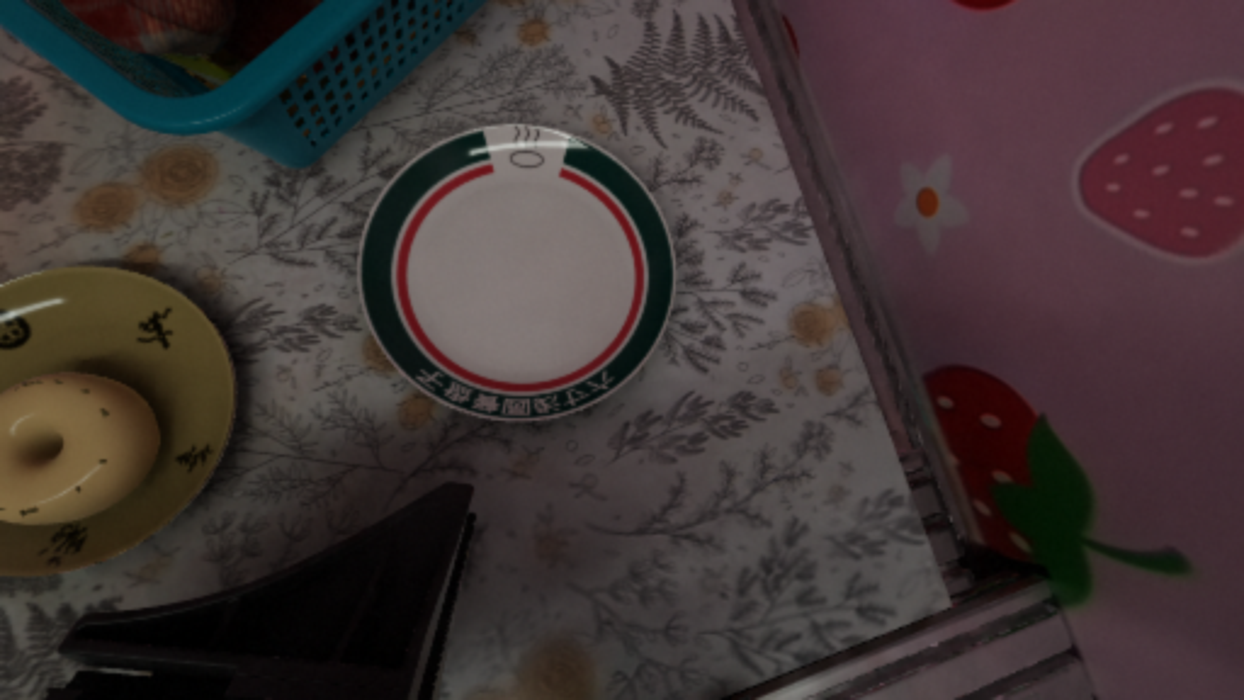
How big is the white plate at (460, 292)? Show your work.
Actual size ≈ 18.2 cm
Edges: (357, 272), (674, 272)
Size in pixels = 674 - 357 = 317 px
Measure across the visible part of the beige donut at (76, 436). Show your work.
Actual size ≈ 6.7 cm
Edges: (80, 374), (80, 519)
Size in pixels = 519 - 374 = 145 px
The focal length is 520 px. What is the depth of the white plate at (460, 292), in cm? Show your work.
Depth = focal length × actual size / size in pixels = 520 × 18.2 / 317 = 29.9 cm
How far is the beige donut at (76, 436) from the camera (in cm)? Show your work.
Depth = focal length × actual size / size in pixels = 520 × 6.7 / 145 = 24.0 cm
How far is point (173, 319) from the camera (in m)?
0.280
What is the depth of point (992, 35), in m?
0.272
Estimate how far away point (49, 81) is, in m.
0.306
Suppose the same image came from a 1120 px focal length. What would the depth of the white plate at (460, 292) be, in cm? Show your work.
Depth = focal length × actual size / size in pixels = 1120 × 18.2 / 317 = 64.3 cm
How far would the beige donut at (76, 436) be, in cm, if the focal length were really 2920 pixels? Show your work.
Depth = focal length × actual size / size in pixels = 2920 × 6.7 / 145 = 134.9 cm
